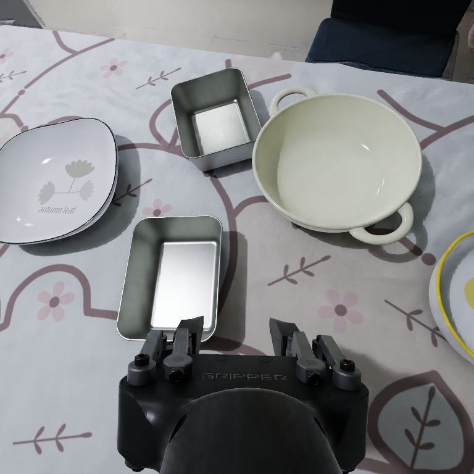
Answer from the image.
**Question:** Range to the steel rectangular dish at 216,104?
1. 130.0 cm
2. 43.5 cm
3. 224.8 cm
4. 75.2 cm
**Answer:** 2. 43.5 cm

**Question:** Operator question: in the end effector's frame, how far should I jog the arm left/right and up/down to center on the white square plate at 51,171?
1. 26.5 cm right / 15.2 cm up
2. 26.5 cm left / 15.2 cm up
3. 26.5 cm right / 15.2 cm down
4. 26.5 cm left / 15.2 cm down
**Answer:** 2. 26.5 cm left / 15.2 cm up

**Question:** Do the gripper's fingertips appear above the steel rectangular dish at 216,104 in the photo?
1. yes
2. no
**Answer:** 2. no

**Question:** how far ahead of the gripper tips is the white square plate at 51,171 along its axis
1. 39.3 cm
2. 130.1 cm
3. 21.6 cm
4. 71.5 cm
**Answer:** 3. 21.6 cm

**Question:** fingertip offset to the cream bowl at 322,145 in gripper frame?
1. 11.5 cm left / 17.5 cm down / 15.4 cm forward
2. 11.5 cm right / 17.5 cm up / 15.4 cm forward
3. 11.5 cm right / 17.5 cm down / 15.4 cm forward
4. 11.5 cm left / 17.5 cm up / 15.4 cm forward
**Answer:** 2. 11.5 cm right / 17.5 cm up / 15.4 cm forward

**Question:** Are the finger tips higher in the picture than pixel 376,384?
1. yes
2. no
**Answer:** 1. yes

